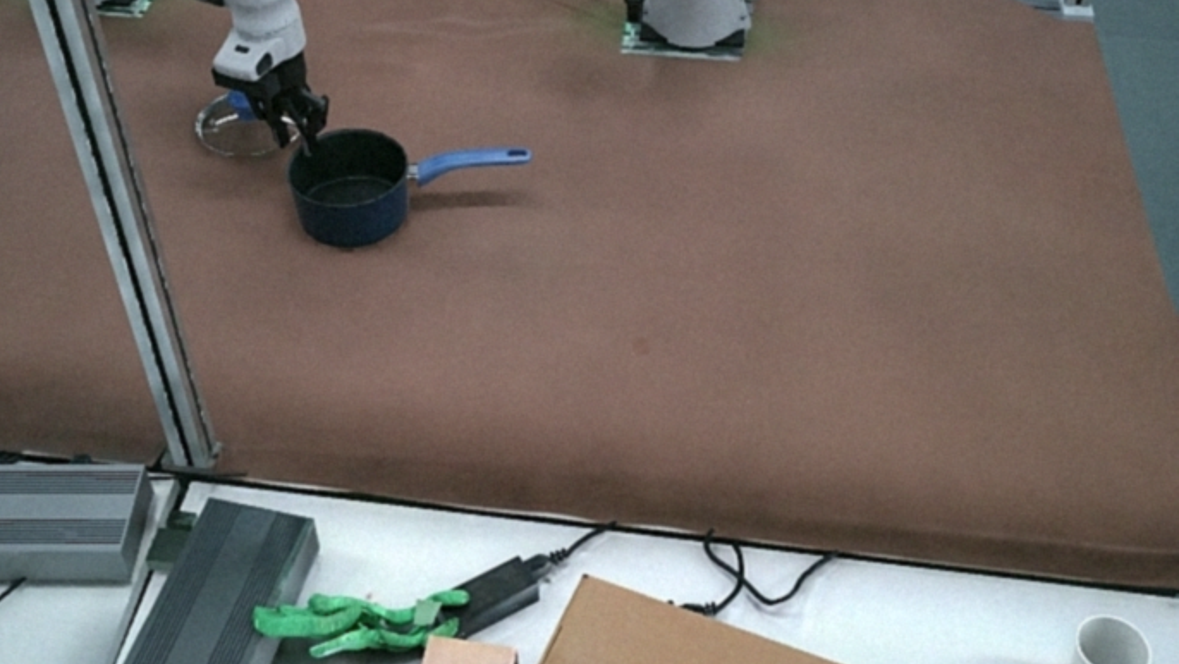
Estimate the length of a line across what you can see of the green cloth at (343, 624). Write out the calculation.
Physical size ~ 21.0 cm
Edges: (254, 627), (458, 621)
Apparent size = sqrt((458 - 254)**2 + (627 - 621)**2) = 204 px
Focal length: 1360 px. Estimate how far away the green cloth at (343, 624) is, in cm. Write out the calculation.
Distance from the camera = focal length * physical size / apparent size = 1360 * 21.0 / 204 = 140.0 cm
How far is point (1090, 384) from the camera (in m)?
1.694
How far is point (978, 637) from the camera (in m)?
1.450
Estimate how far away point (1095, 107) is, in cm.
209.9
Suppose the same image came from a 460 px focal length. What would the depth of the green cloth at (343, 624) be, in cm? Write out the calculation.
Distance from the camera = focal length * physical size / apparent size = 460 * 21.0 / 204 = 47.4 cm
